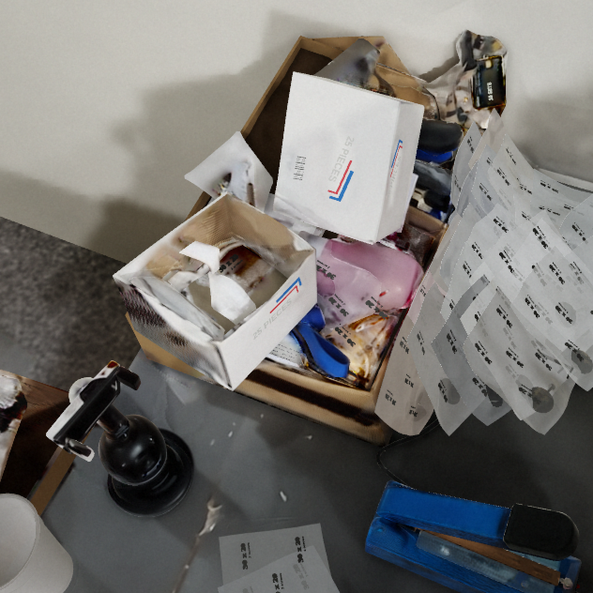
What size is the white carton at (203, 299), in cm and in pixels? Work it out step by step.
Physical span: about 16.8 cm
Edges: (159, 347), (278, 222)
Apparent span = sqrt((278 - 159)^2 + (347 - 222)^2) = 173 px
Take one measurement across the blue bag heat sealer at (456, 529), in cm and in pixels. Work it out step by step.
Physical span: about 19.2 cm
Edges: (381, 497), (577, 581)
Apparent span = sqrt((577 - 381)^2 + (581 - 497)^2) = 213 px
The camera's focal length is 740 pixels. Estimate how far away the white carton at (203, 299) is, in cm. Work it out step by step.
Distance = focal length * physical span / apparent span = 740 * 16.8 / 173 = 71.9 cm
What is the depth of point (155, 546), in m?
0.75
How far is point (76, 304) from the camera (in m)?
1.80
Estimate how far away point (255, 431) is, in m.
0.81
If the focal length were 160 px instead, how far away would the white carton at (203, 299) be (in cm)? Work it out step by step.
Distance = focal length * physical span / apparent span = 160 * 16.8 / 173 = 15.5 cm
